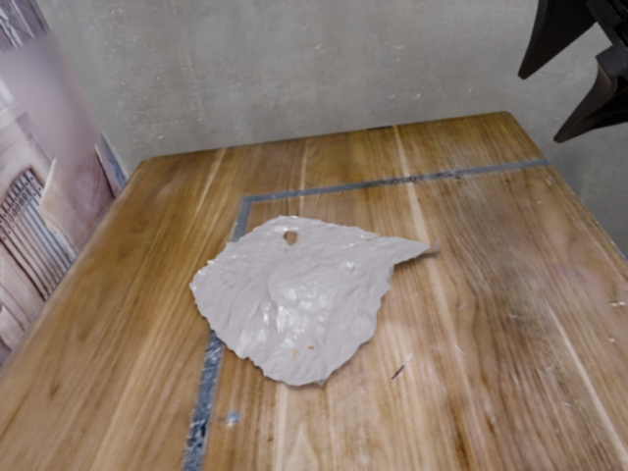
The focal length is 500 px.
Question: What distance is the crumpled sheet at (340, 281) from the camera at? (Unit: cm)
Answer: 61.1 cm

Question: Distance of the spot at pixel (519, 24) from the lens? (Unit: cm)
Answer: 87.1 cm

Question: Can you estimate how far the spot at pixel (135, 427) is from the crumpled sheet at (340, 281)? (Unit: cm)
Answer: 27.3 cm

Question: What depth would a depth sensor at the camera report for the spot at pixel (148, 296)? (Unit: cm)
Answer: 65.4 cm

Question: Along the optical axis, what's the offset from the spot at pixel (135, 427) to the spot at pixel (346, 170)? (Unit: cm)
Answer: 37.0 cm

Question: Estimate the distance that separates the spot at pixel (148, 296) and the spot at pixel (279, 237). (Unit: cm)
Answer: 19.4 cm

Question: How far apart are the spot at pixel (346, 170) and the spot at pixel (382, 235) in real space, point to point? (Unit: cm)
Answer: 20.9 cm

